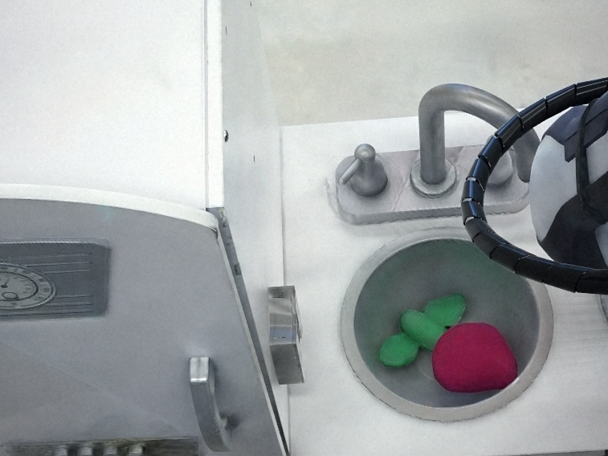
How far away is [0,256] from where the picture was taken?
87.4 cm

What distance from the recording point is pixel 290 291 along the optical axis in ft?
3.648

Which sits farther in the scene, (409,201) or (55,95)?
(409,201)

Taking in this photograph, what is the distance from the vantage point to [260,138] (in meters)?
1.143

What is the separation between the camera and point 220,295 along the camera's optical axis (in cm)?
92.5

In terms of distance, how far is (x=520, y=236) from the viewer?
1.270 meters

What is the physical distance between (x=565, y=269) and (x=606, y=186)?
0.387 feet

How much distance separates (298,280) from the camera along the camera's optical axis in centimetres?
126.9

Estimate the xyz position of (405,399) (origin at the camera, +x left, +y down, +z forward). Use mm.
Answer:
(-77, 130, 1210)

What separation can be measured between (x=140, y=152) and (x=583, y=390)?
465 mm

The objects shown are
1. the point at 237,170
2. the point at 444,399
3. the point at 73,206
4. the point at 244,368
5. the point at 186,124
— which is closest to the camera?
the point at 73,206

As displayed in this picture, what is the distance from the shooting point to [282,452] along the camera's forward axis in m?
1.154

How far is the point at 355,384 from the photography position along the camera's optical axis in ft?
4.010

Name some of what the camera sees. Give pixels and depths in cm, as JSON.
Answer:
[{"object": "faucet handle", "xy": [373, 180], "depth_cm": 126.4}, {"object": "toy faucet", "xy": [430, 141], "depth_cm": 121.5}, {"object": "pink toy", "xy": [468, 368], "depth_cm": 123.3}]

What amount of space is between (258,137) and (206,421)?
213 millimetres

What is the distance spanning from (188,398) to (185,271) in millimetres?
187

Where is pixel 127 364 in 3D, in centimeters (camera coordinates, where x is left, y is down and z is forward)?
(11.2, 8.7, 101.2)

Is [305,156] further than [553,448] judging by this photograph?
Yes
